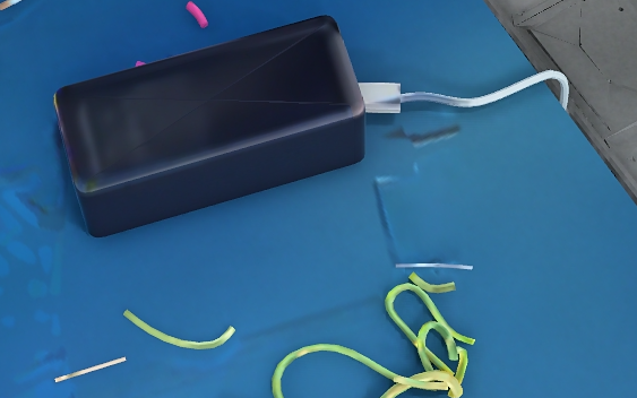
> Check: the white cable seen at 404,97 nearer than 0.3m to camera?
No
> Between the surface at 588,89 and the black power bank seen at 182,131, how far is it?
Around 0.691m
> How far is the surface at 588,89 from me, looking through this camera?
Around 1.421m
> Measure how much further back the surface at 565,69 is relative to the surface at 336,169.
Around 0.603m
> Estimate depth: the surface at 206,94.
Around 0.796m
> Is it more than 0.4m from the camera to the black power bank seen at 182,131?
Yes
> camera to the surface at 591,5 distance pls
Around 1.456m
